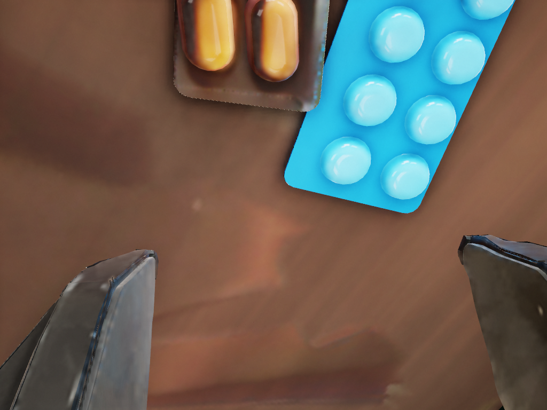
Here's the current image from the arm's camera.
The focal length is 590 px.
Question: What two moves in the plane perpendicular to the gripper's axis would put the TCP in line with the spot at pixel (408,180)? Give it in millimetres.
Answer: right 32 millimetres and down 10 millimetres

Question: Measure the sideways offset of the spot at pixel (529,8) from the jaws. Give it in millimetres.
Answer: right 61 millimetres

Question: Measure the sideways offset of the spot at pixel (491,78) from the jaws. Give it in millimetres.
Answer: right 54 millimetres

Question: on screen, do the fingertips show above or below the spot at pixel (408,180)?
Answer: below

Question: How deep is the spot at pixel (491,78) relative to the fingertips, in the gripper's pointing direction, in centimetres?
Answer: ~5.9 centimetres

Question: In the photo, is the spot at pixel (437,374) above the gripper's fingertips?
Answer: no

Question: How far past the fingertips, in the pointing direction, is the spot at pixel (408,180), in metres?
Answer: ~0.049 metres

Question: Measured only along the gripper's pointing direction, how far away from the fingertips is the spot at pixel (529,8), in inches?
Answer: ~2.4 inches

